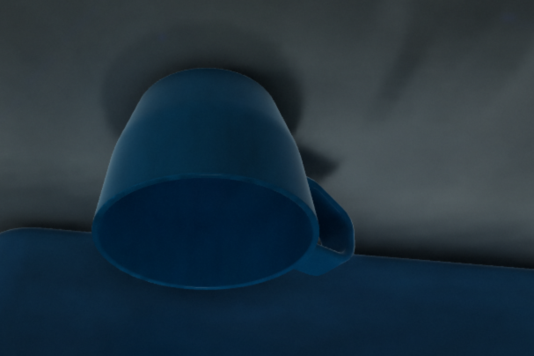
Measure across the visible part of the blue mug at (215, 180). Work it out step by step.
Actual size ≈ 6.2 cm
Opposite edges: (198, 67), (231, 288)
Apparent size = √((231 - 198)² + (288 - 67)²) = 223 px
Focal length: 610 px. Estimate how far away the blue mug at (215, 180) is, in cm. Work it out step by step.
Depth = focal length × actual size / apparent size = 610 × 6.2 / 223 = 17.0 cm
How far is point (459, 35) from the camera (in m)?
0.15
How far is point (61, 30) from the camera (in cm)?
14.7
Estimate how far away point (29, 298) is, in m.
0.20
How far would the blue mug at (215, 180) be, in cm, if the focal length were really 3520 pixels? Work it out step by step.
Depth = focal length × actual size / apparent size = 3520 × 6.2 / 223 = 97.9 cm
